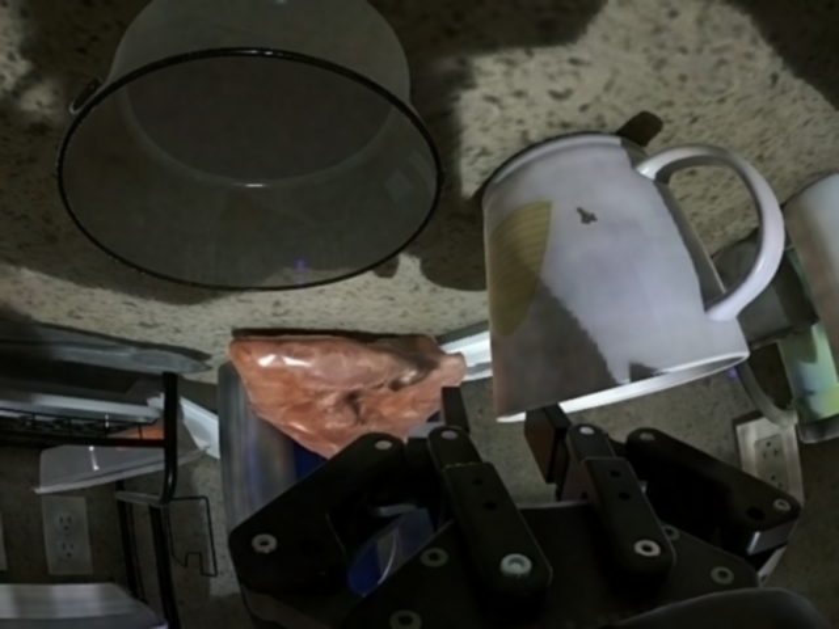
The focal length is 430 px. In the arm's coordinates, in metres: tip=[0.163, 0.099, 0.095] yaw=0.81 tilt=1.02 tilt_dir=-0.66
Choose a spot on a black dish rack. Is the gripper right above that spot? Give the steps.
Black dish rack: at (32, 437)
Where the gripper would land: (454, 203)
Offset right in the picture: about -0.362 m
Offset up in the picture: about -0.116 m
Picture right, in the arm's axes = (cos(yaw), sin(yaw)) = (cos(0.81), sin(0.81)) = (0.689, 0.724)
Picture up, in the arm's axes = (-sin(yaw), cos(yaw)) = (-0.724, 0.689)
Move = offset right * picture right + offset up * picture up = -0.362 * (0.689, 0.724) + (-0.116) * (-0.724, 0.689) = (-0.165, -0.342) m
New position = tip + move = (0.163, 0.099) + (-0.165, -0.342) = (-0.002, -0.243) m
Length of the move = sqrt((-0.165)^2 + (-0.342)^2) = 0.380 m
Lined up (within 0.02 m)? 0.380 >= 0.02, so no
